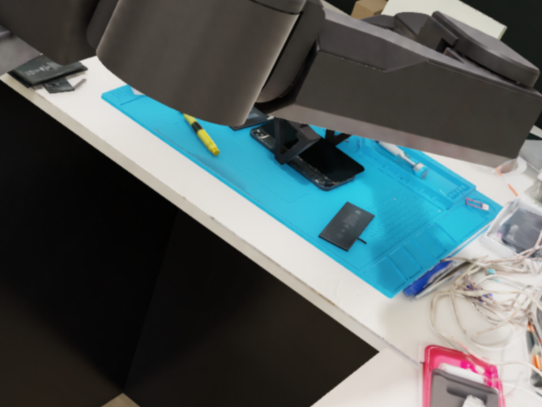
which one is more distant the black battery at 352,228 or the spot at pixel 274,399
Format: JSON
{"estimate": "spot at pixel 274,399"}
Between the spot at pixel 520,49 and the black battery at 352,228, what's the distance in cm? Format: JSON
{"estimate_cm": 51}
Say which is nearer to the lens: the spot at pixel 253,148 or the spot at pixel 437,395. Format: JSON
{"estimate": "spot at pixel 437,395"}
What is the depth value of the black phone screen at 336,169 in cm? Format: JSON
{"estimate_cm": 148}
